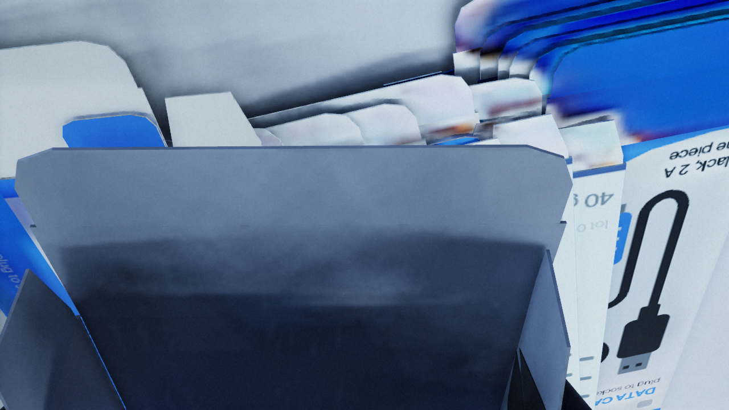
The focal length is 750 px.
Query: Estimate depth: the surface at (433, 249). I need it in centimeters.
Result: About 9.0 centimeters from the camera.
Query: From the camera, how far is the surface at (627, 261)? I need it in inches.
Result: Roughly 8.8 inches from the viewpoint.
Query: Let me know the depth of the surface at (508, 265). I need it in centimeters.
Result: It's about 9.3 centimeters away.
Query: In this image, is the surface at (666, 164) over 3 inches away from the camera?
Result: Yes
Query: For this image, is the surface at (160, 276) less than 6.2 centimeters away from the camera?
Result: No
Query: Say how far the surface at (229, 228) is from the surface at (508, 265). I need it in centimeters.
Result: My estimate is 3.4 centimeters.
